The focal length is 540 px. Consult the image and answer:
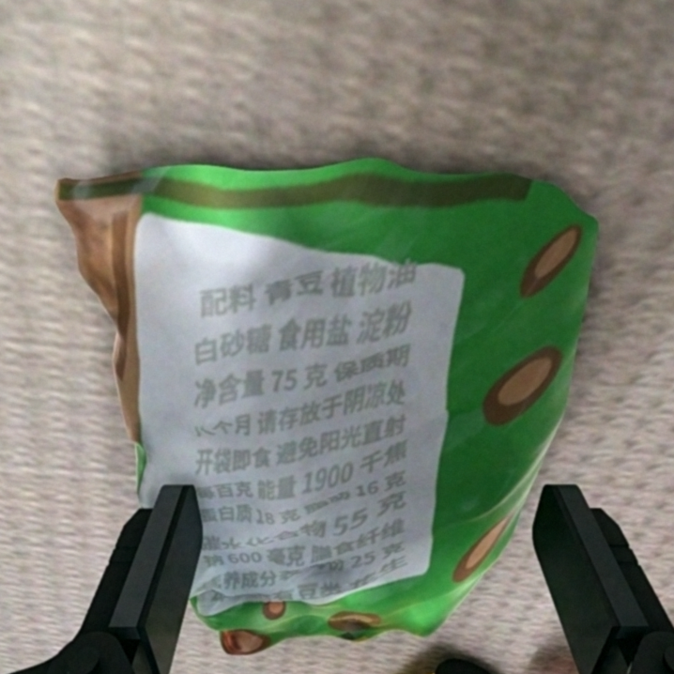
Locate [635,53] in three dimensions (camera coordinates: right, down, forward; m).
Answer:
(0.063, -0.060, 0.115)

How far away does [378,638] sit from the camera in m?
0.224

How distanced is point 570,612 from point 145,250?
0.118m

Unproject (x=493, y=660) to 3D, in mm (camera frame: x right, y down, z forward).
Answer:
(67, 139, 232)

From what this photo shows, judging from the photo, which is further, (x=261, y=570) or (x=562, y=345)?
(x=261, y=570)

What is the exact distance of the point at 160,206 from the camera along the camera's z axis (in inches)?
4.26

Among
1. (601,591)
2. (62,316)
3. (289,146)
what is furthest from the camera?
(62,316)

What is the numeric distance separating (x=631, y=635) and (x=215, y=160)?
13.0cm

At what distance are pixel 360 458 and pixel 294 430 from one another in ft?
0.059

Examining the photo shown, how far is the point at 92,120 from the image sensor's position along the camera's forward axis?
0.122m

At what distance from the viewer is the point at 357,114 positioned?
121 mm

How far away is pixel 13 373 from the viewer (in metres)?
0.157

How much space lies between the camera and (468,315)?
0.118 meters

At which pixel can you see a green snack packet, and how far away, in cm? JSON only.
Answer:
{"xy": [382, 375], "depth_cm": 12.3}

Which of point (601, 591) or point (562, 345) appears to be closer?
point (601, 591)

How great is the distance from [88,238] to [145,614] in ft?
0.241

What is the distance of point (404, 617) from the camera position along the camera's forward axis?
16.8 cm

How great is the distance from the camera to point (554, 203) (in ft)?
0.375
